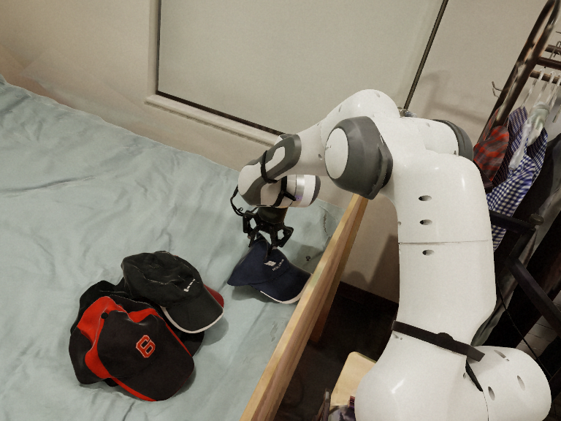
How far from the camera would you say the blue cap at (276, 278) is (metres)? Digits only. 1.15
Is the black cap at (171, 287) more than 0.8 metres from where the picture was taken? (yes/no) yes
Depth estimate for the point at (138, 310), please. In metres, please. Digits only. 0.96
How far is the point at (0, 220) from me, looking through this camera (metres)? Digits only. 1.24
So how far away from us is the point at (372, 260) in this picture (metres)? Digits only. 2.26
